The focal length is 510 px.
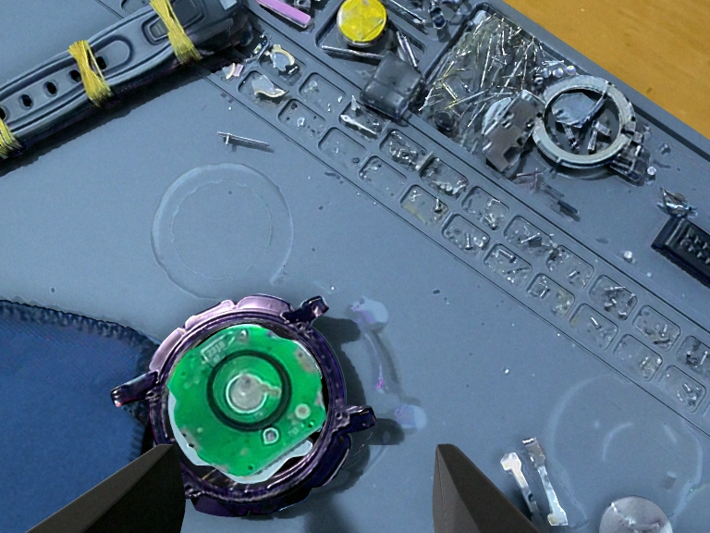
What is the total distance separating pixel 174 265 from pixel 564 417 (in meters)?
0.12

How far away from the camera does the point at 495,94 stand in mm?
147

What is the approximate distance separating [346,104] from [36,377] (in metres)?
0.12

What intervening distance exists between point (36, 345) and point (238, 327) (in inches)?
2.30

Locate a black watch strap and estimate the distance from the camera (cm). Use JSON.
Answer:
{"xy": [96, 78], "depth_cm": 14.2}

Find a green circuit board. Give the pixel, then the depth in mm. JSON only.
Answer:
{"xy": [242, 372], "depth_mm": 127}

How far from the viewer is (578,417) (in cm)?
14.4

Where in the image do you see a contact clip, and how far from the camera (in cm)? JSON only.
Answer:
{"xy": [557, 513], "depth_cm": 13.7}

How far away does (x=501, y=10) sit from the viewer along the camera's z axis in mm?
154

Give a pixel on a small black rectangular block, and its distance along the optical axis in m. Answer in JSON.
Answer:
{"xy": [673, 241], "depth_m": 0.146}

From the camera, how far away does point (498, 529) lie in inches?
2.23

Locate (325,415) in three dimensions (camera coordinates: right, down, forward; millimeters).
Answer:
(-7, 37, 126)

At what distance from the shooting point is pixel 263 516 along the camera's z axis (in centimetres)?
14.0

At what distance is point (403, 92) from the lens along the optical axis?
0.477 feet

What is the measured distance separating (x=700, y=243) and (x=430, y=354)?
8.3cm

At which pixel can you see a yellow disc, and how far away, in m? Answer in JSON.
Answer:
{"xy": [361, 20], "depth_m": 0.146}

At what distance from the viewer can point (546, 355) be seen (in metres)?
0.14

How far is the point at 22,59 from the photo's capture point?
0.502 ft

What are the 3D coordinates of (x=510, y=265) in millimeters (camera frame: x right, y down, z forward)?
(45, 0, 148)

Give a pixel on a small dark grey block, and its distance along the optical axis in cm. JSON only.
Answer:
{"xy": [379, 94], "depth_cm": 14.5}
